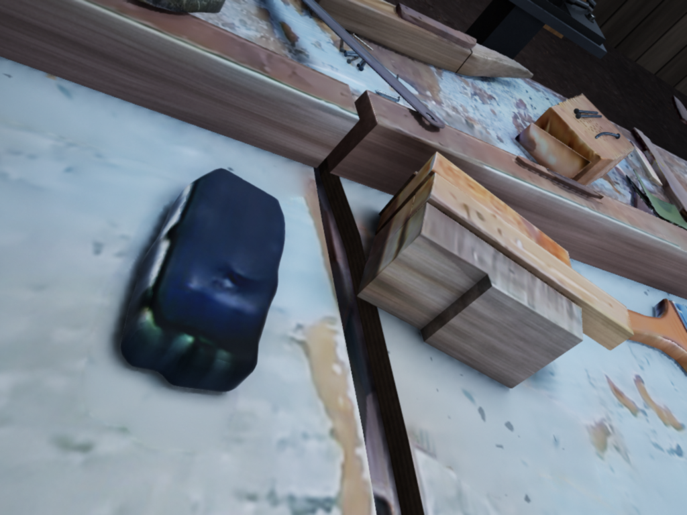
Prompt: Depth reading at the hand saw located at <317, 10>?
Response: About 521 millimetres

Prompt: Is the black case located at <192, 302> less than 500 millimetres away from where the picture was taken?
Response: Yes

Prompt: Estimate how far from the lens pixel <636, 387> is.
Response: About 518 millimetres

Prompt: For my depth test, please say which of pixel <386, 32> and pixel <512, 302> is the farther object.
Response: Pixel <386, 32>

